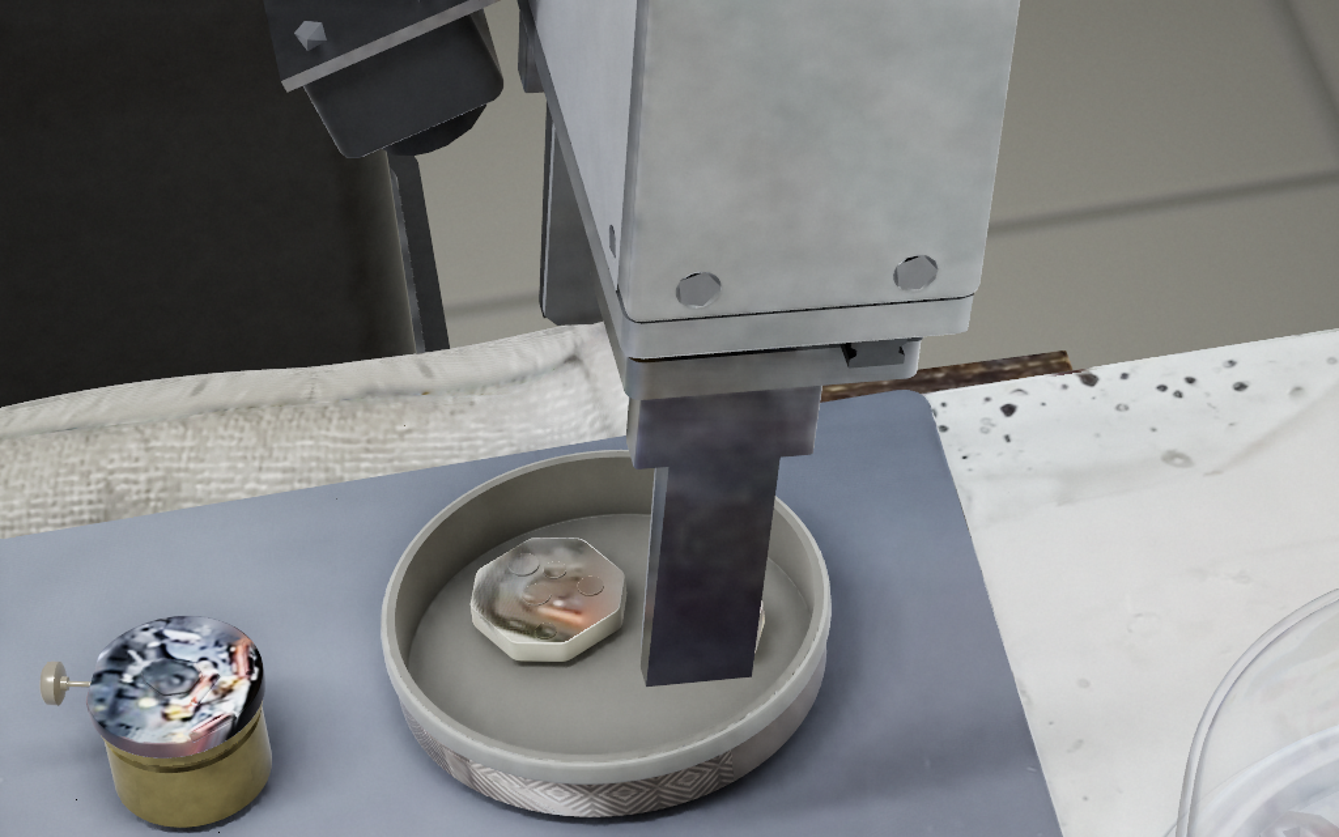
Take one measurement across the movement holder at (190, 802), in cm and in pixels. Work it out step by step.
Physical span ≈ 2.4 cm
Edges: (116, 789), (271, 754)
Span in pixels = √((271 − 116)² + (789 − 754)²) = 159 px
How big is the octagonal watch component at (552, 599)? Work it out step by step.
Physical span ≈ 2.4 cm
Edges: (470, 599), (626, 599)
Span in pixels = 626 − 470 = 156 px
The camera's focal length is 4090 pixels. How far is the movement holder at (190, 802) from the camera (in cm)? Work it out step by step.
Depth = focal length × physical span ÷ span in pixels = 4090 × 2.4 ÷ 159 = 61.7 cm
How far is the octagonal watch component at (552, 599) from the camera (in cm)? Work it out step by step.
Depth = focal length × physical span ÷ span in pixels = 4090 × 2.4 ÷ 156 = 62.9 cm
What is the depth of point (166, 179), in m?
0.929
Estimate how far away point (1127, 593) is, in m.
0.636
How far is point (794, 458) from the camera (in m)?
0.662
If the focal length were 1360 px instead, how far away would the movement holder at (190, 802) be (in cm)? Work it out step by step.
Depth = focal length × physical span ÷ span in pixels = 1360 × 2.4 ÷ 159 = 20.5 cm
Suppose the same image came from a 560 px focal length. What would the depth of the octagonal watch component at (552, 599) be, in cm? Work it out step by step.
Depth = focal length × physical span ÷ span in pixels = 560 × 2.4 ÷ 156 = 8.6 cm
